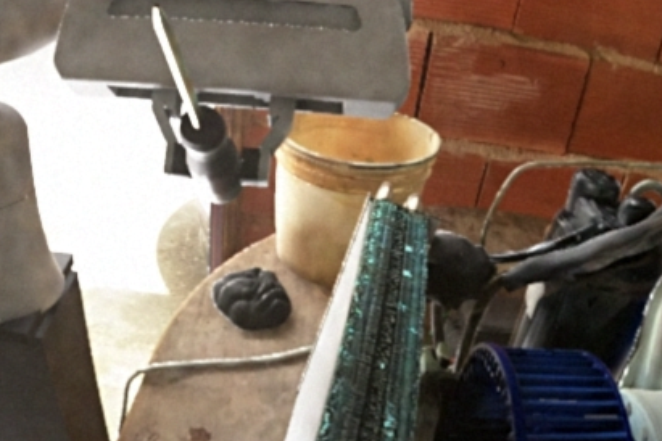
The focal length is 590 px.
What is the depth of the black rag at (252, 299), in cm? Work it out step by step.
True size ≈ 8.7 cm
Edge pixels: (215, 308), (287, 292)
Size in the image = √((287 − 215)² + (308 − 292)²) = 74 px
Depth = focal length × true size ÷ size in the image = 590 × 8.7 ÷ 74 = 69.4 cm
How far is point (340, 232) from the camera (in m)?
0.70
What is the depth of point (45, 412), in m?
0.67
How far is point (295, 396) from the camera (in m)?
0.57
